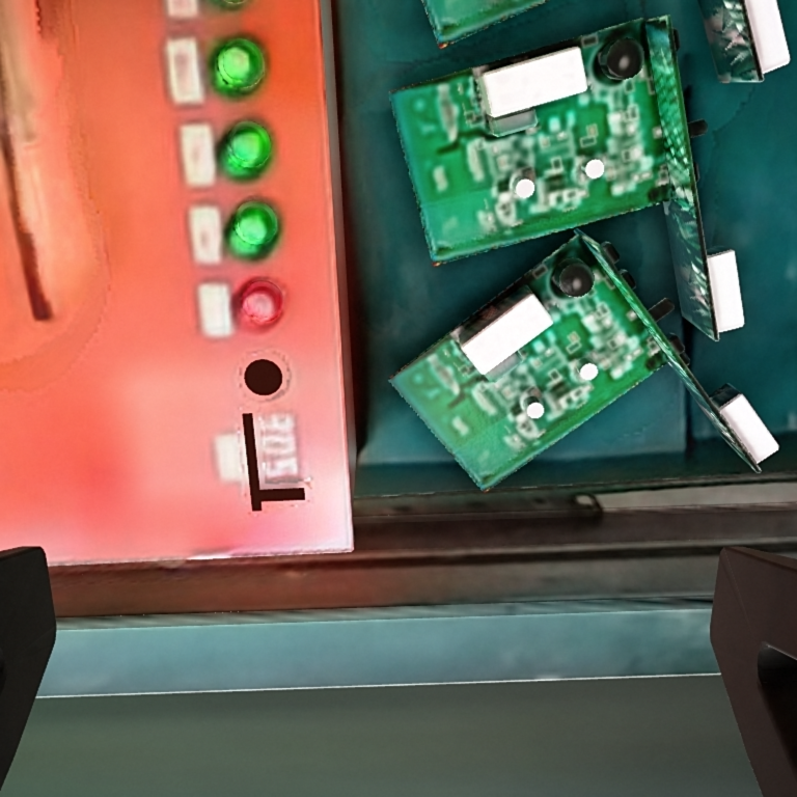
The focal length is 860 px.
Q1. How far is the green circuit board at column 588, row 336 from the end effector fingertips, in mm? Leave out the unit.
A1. 204

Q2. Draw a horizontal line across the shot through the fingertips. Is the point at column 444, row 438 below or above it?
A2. above

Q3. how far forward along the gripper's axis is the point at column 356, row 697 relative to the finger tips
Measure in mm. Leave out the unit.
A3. 161

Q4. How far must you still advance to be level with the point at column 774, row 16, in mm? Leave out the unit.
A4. 173

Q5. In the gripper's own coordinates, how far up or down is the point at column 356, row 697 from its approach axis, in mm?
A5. 143 down

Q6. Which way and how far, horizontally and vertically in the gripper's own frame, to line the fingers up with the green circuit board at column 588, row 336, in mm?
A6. 69 right / 15 down

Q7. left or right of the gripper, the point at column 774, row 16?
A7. right

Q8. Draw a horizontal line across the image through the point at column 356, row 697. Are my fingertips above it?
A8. yes

